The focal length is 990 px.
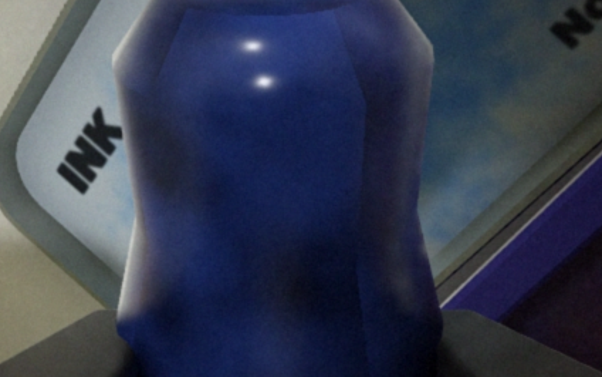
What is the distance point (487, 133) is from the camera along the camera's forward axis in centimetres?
13.5

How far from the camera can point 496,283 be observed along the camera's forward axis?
0.14 m

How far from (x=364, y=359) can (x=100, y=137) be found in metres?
0.11

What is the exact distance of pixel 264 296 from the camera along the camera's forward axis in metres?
0.05

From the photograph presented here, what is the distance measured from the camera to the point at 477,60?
0.13 m

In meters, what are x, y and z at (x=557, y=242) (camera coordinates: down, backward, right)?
(0.007, -0.131, 0.033)

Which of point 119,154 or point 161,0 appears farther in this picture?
point 119,154

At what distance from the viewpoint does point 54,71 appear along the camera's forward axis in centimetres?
15.7

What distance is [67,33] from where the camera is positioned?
15.0 centimetres

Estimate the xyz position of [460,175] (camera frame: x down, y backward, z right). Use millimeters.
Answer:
(-2, -139, 22)

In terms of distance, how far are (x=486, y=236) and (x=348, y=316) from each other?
8.5 cm

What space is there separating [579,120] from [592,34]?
1.1cm

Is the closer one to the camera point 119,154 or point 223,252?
point 223,252

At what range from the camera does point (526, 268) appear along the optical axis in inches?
5.29

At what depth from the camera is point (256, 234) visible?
5.1 cm

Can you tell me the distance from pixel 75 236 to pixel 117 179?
0.02m

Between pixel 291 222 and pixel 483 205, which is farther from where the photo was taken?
pixel 483 205
